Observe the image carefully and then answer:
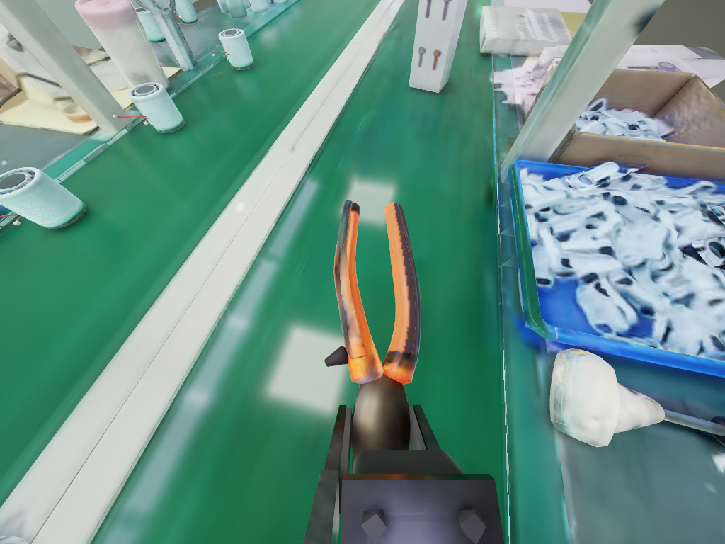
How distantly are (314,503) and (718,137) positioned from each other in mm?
569

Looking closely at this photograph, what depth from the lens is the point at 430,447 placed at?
10.4cm

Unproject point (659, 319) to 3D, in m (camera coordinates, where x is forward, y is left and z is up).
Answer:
(0.213, -0.272, -0.044)

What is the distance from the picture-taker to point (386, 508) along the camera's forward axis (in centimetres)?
4.0

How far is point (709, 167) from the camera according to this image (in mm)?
273

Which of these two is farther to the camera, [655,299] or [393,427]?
[655,299]

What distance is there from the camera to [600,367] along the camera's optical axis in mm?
184

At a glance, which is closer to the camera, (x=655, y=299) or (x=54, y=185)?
(x=655, y=299)

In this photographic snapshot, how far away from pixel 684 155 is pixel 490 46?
1.708ft

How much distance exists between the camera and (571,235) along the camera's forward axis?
0.253m

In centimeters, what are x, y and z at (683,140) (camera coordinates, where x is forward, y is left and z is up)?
(33.1, -45.7, 18.7)

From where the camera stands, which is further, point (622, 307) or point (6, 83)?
point (6, 83)

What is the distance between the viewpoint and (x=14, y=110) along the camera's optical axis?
49.1cm

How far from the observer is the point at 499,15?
2.090 feet

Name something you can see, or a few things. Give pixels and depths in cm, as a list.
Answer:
- yellow mat [20,112]: 48.6 cm
- orange handled pliers [377,415]: 12.5 cm

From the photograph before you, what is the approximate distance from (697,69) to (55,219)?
1027 mm

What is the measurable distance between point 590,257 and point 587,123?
282 mm

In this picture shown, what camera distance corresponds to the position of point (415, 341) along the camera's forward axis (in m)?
0.146
